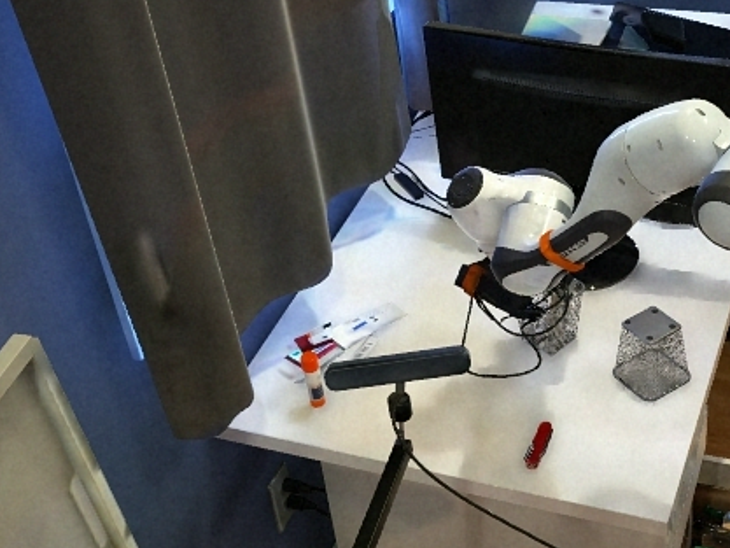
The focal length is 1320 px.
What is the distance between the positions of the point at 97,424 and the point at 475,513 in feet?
2.106

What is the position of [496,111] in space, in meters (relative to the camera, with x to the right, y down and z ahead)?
(0.226, -0.280, 2.258)

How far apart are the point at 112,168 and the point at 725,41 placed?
1750 mm

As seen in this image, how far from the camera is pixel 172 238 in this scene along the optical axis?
174.9 cm

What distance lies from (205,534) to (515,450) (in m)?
0.560

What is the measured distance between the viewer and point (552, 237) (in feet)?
5.853

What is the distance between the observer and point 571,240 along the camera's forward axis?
175.3 centimetres

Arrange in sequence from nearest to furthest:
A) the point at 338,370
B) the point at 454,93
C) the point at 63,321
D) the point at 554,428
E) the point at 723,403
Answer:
the point at 338,370
the point at 63,321
the point at 554,428
the point at 454,93
the point at 723,403

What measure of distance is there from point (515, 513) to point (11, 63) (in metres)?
1.055

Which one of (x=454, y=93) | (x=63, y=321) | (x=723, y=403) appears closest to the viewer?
(x=63, y=321)

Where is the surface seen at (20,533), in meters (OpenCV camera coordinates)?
(-0.342, 0.257, 1.316)

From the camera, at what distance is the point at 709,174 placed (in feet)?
5.129

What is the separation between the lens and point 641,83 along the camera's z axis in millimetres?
2101

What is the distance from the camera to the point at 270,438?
6.991ft

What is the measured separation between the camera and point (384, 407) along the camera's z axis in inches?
84.56

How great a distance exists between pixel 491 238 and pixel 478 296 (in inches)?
4.67

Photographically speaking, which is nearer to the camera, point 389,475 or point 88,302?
point 389,475

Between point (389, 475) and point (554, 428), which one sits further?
point (554, 428)

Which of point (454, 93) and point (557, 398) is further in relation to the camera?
point (454, 93)

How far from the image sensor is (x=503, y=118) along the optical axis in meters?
2.259

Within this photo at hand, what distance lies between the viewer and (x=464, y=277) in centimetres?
205.6

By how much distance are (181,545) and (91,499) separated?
736 millimetres

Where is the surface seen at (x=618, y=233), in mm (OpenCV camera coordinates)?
(332, -53, 1724)
